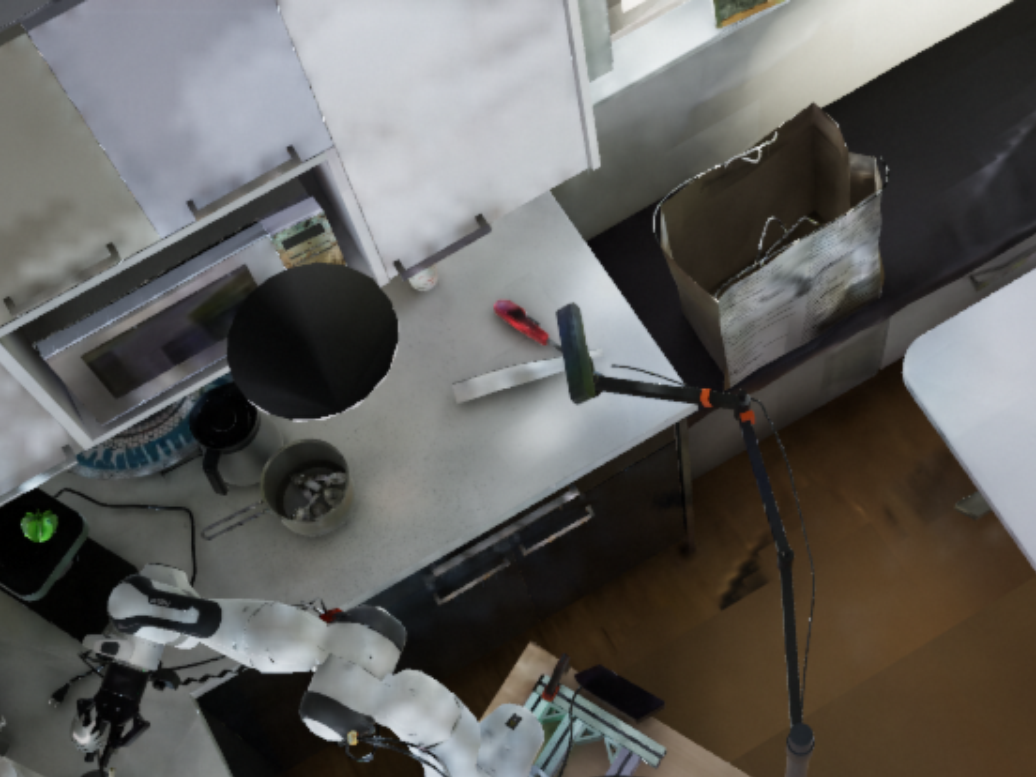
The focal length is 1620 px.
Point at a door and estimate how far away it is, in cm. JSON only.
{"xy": [231, 72], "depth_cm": 213.3}
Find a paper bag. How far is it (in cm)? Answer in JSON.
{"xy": [798, 188], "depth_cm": 358.9}
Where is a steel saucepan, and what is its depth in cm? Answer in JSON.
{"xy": [282, 460], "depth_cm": 313.0}
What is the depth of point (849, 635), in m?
3.861
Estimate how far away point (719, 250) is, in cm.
356.9
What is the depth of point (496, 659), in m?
3.945
